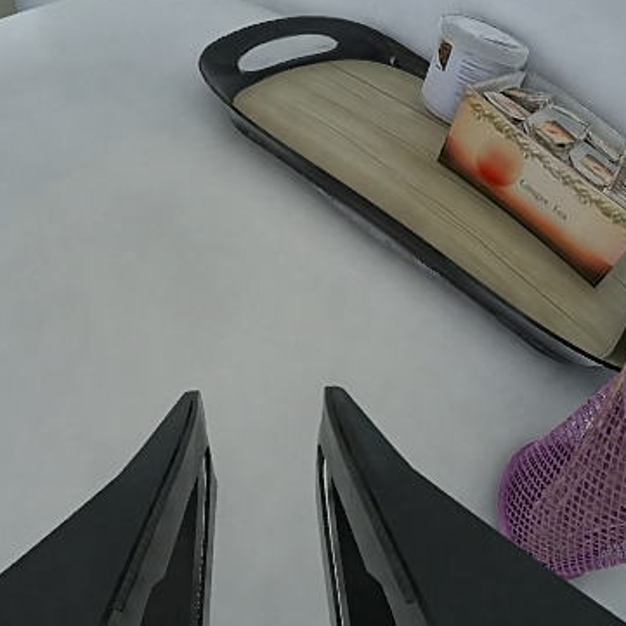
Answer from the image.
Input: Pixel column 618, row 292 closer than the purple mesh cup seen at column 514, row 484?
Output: Nope
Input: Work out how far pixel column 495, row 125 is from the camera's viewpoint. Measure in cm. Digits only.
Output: 31.1
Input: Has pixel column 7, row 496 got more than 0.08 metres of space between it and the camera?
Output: Yep
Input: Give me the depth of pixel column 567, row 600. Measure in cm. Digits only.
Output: 3.7
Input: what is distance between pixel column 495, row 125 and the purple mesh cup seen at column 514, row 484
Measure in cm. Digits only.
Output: 24.6
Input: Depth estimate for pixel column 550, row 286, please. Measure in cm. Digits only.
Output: 30.7
